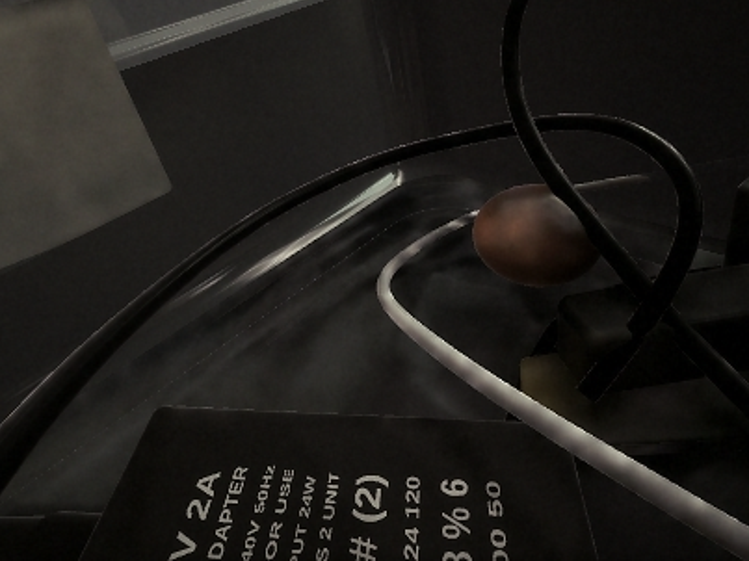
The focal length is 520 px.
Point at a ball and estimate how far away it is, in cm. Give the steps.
Position in the image: (538, 233)
Edge pixels: (499, 193), (559, 284)
Size in the image = √((559 - 499)² + (284 - 193)²) = 109 px
True size ≈ 2.8 cm
Distance = focal length × true size / size in the image = 520 × 2.8 / 109 = 13.4 cm
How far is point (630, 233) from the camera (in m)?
0.192
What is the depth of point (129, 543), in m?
0.082
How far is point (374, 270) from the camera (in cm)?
20.0
